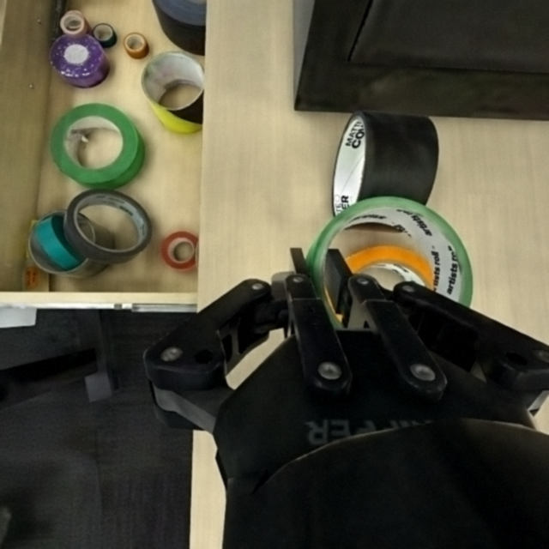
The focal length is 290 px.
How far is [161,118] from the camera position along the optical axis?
0.409 m

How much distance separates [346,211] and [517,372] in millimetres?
103

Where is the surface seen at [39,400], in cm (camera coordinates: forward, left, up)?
(103.5, 85.0, -45.5)

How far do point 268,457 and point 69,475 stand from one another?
137.4 cm

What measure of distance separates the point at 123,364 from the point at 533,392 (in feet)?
3.978

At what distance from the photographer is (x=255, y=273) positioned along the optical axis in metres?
0.258

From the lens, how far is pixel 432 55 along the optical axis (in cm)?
21.2

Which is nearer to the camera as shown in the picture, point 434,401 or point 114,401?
point 434,401

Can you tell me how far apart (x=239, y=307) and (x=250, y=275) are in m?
0.151

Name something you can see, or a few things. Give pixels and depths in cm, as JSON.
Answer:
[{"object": "small orange tape", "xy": [130, 40], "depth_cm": 43.8}, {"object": "small blue tape", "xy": [96, 33], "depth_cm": 43.5}, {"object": "purple tape", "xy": [83, 62], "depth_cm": 41.1}, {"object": "green tape", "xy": [414, 220], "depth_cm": 16.7}, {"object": "dark grey tape", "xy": [134, 208], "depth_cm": 38.8}]

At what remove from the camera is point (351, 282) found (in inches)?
5.01

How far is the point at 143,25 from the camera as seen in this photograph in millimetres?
448

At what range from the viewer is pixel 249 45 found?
0.933 feet

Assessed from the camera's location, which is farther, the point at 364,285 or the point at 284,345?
the point at 364,285

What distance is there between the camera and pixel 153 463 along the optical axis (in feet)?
3.399

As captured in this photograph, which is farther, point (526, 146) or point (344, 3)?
point (526, 146)

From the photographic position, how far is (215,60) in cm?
28.0

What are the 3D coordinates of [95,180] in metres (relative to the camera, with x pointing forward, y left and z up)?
(0.387, 0.242, 0.127)
